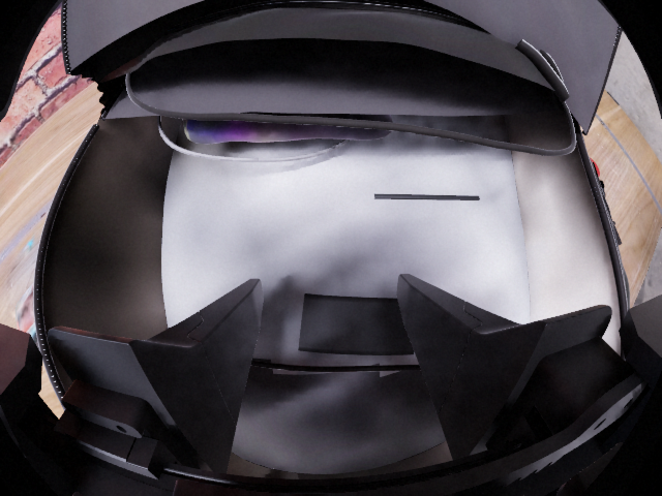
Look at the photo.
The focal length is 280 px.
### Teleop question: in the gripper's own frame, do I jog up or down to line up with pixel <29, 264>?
down

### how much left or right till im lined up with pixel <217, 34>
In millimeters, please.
45 left

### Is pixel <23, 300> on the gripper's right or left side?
left

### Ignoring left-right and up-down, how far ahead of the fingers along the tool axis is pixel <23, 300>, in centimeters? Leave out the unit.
5.1

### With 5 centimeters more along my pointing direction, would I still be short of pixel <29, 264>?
yep

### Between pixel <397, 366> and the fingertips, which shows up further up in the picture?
the fingertips

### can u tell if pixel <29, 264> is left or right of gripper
left

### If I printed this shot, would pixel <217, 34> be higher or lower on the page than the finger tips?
higher

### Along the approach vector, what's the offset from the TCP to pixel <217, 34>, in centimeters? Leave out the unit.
1.4

